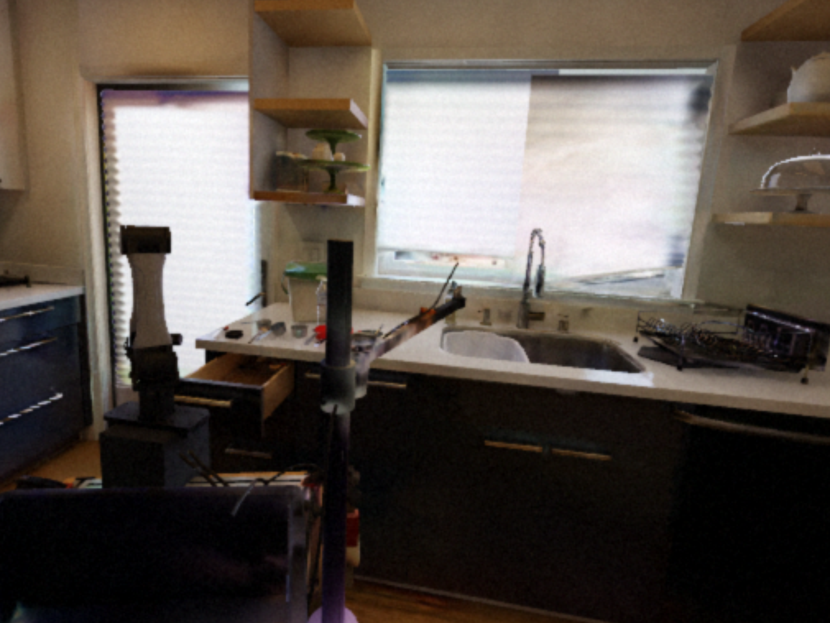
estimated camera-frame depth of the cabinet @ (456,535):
1.32 meters.
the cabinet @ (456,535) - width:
0.40 meters.
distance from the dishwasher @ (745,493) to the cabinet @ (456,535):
0.87 meters.
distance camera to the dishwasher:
1.17 meters.
